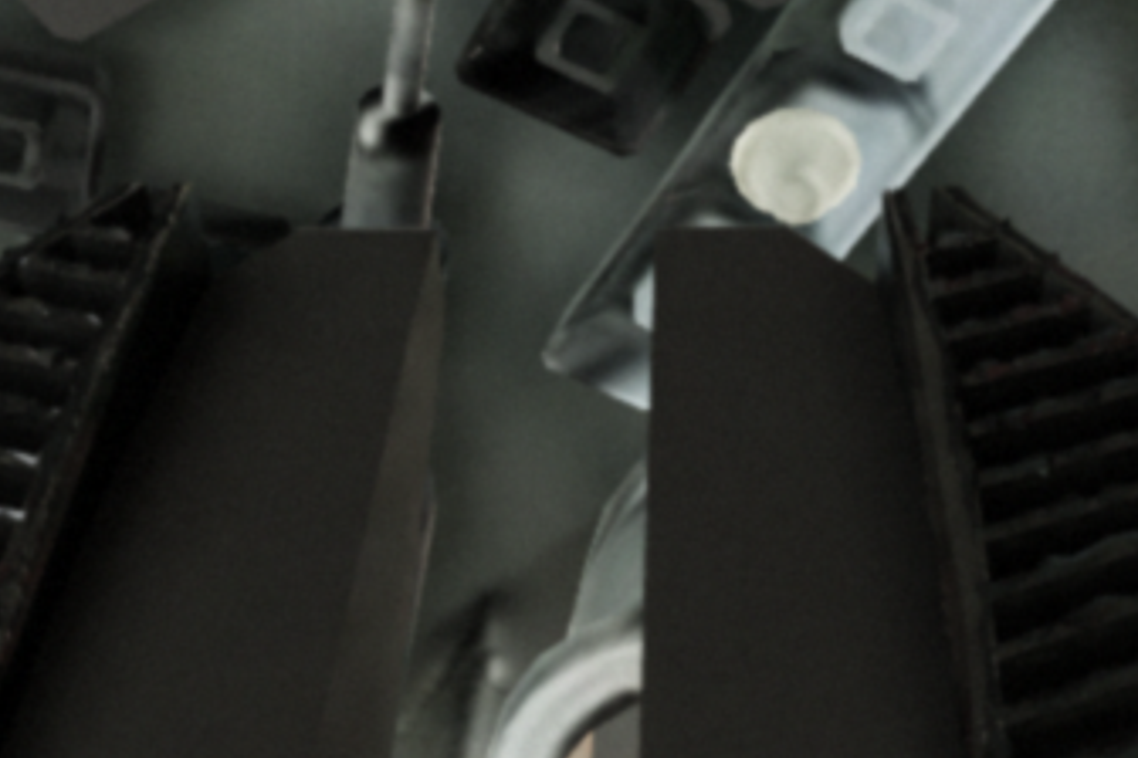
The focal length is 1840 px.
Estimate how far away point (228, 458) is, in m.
0.10
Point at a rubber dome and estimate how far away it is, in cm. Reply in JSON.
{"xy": [794, 174], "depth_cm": 14.9}
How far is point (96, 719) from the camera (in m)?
0.08
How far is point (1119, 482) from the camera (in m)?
0.10
